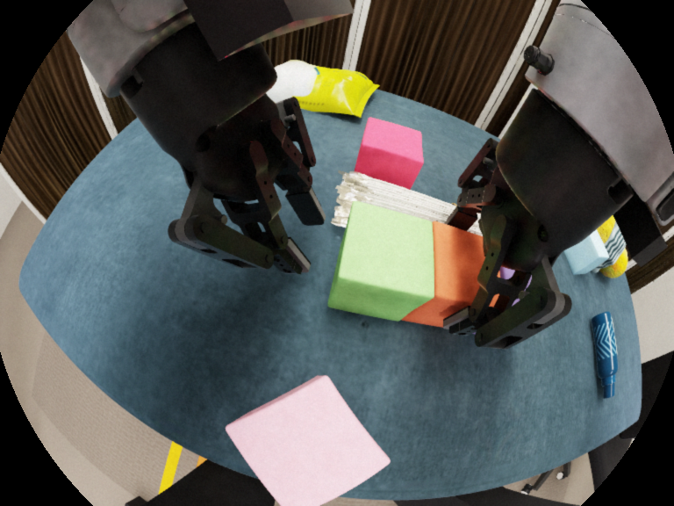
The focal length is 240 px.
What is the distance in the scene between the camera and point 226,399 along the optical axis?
0.16 m

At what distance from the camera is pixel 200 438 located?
139 mm

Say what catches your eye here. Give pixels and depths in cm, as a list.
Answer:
- pink cube [282, 437]: 10.3 cm
- blue bottle [599, 326]: 22.0 cm
- green cube [398, 252]: 17.2 cm

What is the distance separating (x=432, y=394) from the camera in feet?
0.61

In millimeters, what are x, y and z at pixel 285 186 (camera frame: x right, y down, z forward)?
(-40, -52, 183)

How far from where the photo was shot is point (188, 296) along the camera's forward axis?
0.20 metres

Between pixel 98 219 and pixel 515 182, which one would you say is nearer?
pixel 515 182

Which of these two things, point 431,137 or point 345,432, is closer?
point 345,432

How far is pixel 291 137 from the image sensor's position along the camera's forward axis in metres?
0.17

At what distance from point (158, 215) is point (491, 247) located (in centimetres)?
33.3

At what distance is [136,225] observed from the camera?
226 millimetres

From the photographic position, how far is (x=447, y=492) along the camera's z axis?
0.13 m

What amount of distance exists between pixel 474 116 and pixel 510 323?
93.1 centimetres

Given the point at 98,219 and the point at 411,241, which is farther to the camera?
the point at 98,219

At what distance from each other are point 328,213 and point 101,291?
0.943 ft

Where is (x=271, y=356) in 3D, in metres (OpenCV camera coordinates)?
(-0.056, 0.088, 0.188)

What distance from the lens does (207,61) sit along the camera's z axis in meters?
0.06

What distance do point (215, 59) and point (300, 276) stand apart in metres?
0.19
